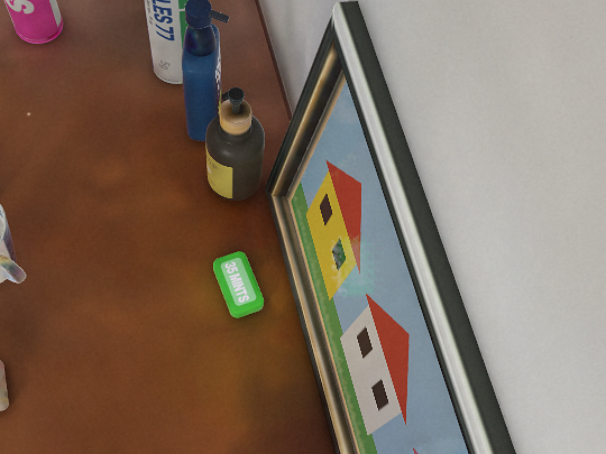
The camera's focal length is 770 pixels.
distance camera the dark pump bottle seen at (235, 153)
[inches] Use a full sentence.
From the lens, the dark pump bottle seen at (235, 153) is about 37.2 inches away.
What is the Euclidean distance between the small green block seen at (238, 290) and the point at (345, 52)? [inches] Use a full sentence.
The segment joining the small green block seen at (238, 290) and the point at (345, 52) has a length of 14.4 inches.
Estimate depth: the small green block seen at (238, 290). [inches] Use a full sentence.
Along the camera's viewing axis, the small green block seen at (238, 290) is 38.5 inches out.
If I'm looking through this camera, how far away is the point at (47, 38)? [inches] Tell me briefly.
The point at (47, 38) is at a depth of 44.5 inches.
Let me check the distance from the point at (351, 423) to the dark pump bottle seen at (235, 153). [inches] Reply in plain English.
Straight-line distance, the point at (351, 423) to the dark pump bottle seen at (235, 153): 13.8 inches.
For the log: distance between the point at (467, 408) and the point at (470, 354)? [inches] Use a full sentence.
The estimated distance from the point at (470, 354) to the point at (467, 408) is 1.7 inches.
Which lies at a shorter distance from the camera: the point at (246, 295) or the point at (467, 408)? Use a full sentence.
Of the two, the point at (246, 295) and the point at (467, 408), the one nearest the camera is the point at (467, 408).
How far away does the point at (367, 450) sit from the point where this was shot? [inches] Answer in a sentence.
The distance from the camera to the point at (367, 450) comes out to 33.8 inches.
